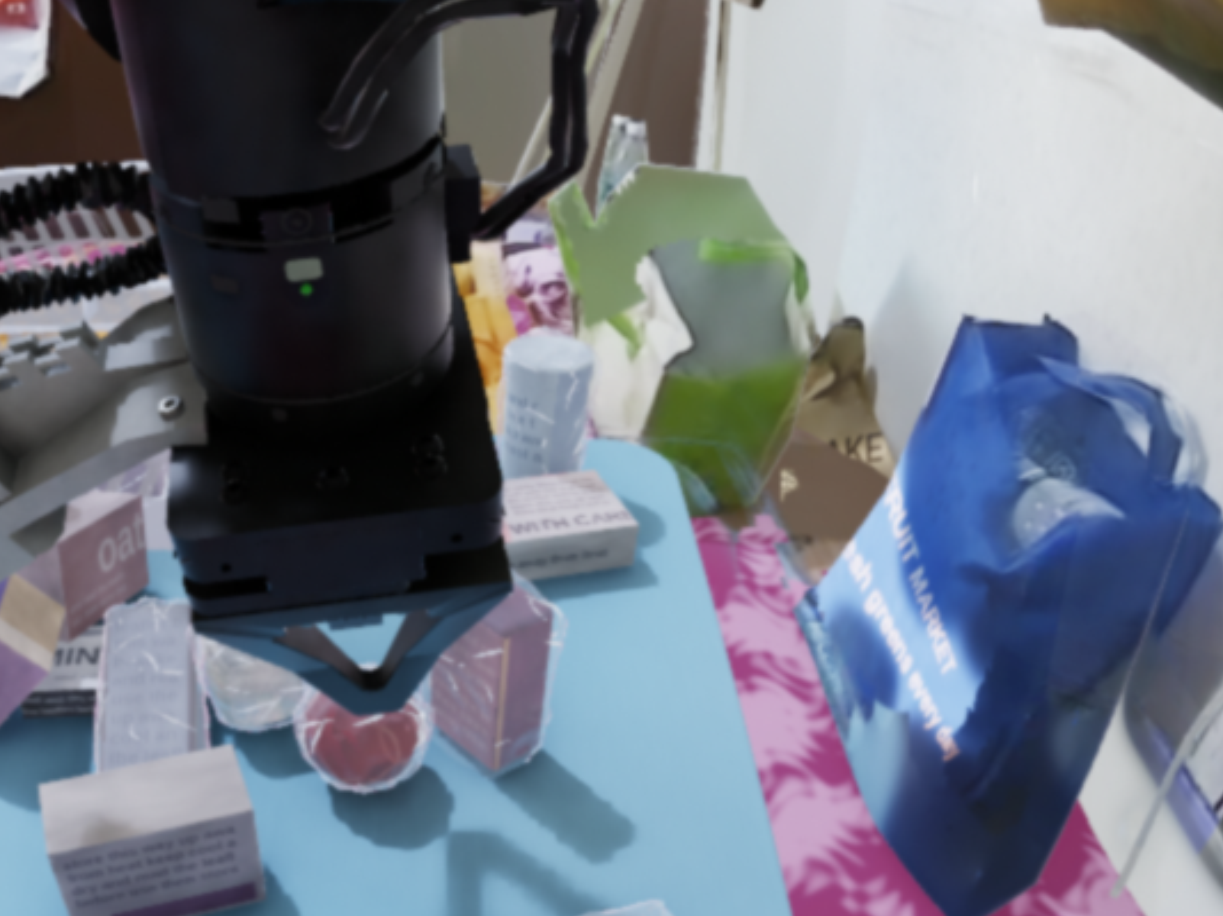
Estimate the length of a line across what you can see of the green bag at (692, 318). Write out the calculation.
Actual size ≈ 32.9 cm
Edges: (663, 165), (731, 514)
Apparent size = √((731 - 663)² + (514 - 165)²) = 356 px
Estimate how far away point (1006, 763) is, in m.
0.603
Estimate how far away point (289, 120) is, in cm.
15.8
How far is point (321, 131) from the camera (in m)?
0.161
